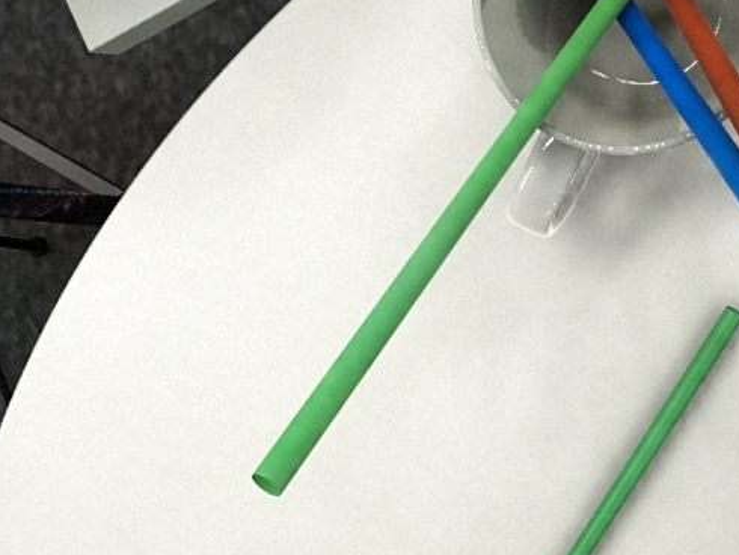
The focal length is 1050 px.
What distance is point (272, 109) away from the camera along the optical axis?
446mm

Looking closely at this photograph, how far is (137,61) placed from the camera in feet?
4.197

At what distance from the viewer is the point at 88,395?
1.636 ft

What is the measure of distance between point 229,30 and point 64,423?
2.661ft

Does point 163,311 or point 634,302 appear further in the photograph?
point 163,311

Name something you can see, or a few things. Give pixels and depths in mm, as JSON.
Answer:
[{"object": "green stick", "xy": [394, 309], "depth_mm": 261}]

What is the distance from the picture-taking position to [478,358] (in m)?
0.435

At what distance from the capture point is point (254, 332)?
0.466m

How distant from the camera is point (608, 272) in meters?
0.412

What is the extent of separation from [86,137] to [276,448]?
45.15 inches

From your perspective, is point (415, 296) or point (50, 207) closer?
point (415, 296)

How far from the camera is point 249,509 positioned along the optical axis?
1.579ft

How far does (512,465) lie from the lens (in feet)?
1.436

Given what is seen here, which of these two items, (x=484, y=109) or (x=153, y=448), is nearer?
(x=484, y=109)

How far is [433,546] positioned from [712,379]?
141 millimetres

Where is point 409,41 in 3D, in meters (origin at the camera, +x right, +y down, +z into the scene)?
(0.016, -0.094, 0.423)

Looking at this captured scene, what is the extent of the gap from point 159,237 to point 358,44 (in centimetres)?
12.5

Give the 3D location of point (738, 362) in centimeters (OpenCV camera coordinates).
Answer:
(14.3, 3.3, 40.2)
